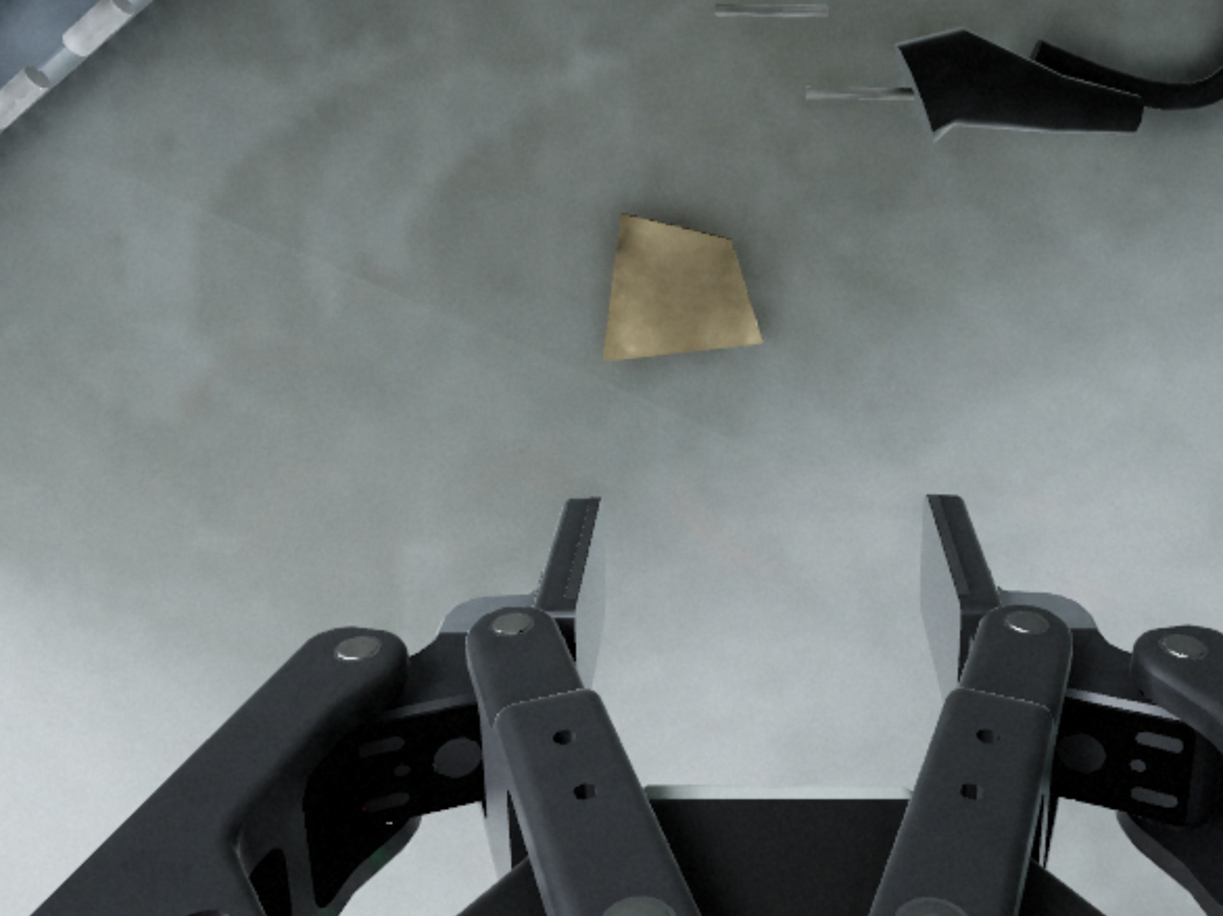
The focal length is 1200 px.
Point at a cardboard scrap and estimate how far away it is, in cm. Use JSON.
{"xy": [664, 272], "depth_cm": 26.4}
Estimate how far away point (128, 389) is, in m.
0.272
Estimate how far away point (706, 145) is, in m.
0.258
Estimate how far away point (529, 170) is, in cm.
25.9
